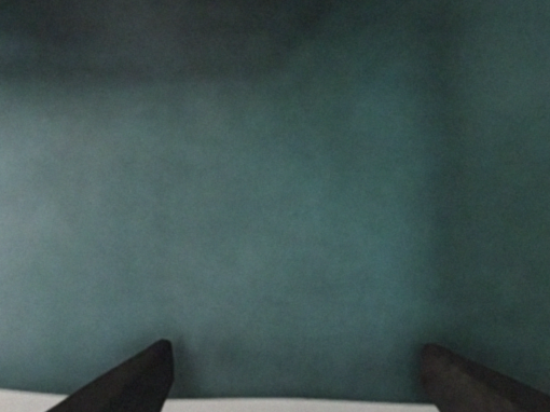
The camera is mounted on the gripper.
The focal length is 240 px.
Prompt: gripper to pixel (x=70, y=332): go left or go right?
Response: left

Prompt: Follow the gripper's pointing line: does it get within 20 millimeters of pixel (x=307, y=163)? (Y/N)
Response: N

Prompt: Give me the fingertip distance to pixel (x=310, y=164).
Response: 5.9 centimeters

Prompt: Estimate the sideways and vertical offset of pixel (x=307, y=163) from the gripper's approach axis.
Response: 0.5 centimeters right; 5.8 centimeters up

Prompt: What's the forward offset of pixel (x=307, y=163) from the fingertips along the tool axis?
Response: 1.1 centimeters

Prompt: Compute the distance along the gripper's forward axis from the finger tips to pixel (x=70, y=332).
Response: 0.9 centimeters

